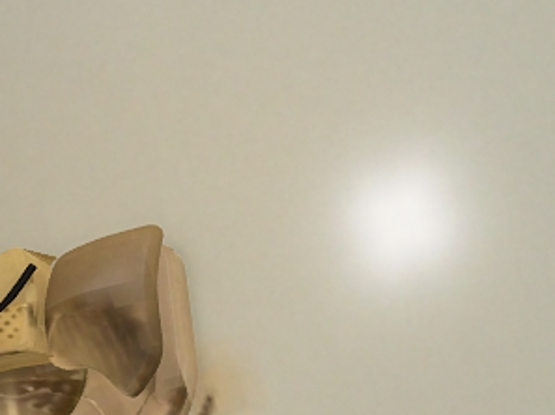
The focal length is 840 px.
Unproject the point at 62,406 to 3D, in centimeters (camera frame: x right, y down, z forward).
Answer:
(-15.6, 14.4, 59.0)

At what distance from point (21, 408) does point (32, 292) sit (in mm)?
85

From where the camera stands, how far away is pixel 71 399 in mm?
594

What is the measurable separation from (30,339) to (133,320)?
71mm

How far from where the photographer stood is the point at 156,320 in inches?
23.13

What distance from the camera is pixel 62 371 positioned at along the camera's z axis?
598 millimetres

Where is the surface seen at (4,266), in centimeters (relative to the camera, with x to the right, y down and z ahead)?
(-19.5, 4.2, 59.0)

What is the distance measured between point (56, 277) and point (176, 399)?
123 mm

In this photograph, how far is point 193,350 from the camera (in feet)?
2.068

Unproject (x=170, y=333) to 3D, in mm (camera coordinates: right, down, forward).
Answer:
(-80, 94, 617)

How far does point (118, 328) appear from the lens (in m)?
0.577

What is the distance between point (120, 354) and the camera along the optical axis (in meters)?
0.574

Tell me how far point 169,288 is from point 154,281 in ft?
0.114

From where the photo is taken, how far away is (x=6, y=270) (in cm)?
58.9

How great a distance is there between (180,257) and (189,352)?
8.3 centimetres

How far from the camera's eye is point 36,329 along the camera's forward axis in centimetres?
56.6

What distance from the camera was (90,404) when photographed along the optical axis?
593mm

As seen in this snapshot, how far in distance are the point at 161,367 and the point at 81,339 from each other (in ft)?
0.218
